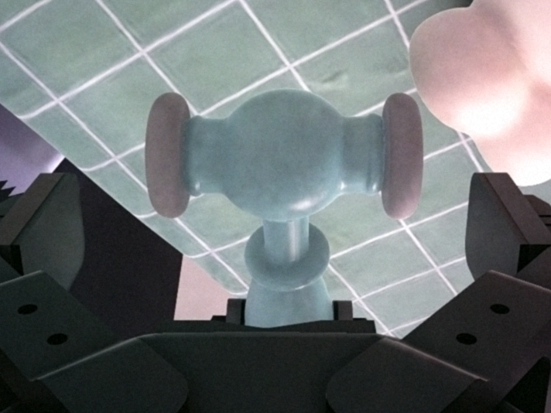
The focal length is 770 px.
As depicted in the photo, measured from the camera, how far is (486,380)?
8.6 centimetres

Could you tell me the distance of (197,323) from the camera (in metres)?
0.11

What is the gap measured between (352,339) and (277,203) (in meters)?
0.09

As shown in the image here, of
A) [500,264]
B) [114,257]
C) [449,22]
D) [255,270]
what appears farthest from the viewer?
[114,257]

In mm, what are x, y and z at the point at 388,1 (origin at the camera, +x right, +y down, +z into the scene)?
(45, -81, 300)

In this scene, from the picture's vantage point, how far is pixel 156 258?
71.8 cm

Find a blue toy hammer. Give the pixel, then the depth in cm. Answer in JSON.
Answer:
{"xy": [299, 176], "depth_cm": 19.2}

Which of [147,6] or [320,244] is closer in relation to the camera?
[320,244]

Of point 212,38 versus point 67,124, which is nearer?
point 212,38

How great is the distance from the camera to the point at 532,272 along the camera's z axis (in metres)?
0.12

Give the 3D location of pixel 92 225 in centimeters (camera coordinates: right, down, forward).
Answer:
(-15.4, 1.6, 65.0)

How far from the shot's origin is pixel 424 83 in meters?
0.27

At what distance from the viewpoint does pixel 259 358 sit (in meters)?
0.10

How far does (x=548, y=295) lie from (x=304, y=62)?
231 millimetres

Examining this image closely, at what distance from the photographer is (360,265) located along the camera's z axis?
0.41 meters

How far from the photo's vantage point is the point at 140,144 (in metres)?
0.35

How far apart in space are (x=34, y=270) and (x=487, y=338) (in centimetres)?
8.3
